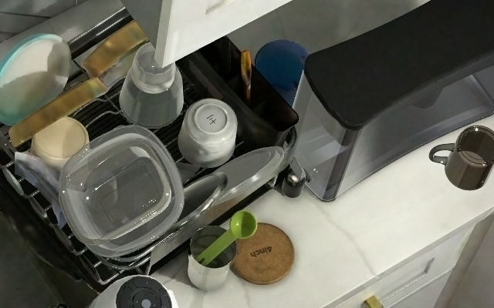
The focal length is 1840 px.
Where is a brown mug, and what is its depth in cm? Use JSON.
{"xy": [466, 150], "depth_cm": 277.9}
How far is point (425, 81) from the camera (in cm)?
262.6
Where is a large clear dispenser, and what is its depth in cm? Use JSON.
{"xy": [377, 146], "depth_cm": 272.9}
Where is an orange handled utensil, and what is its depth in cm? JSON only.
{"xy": [244, 57], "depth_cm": 267.3}
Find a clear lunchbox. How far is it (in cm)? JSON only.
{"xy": [104, 204], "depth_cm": 262.2}
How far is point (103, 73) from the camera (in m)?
2.706
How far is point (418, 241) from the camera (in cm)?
279.7
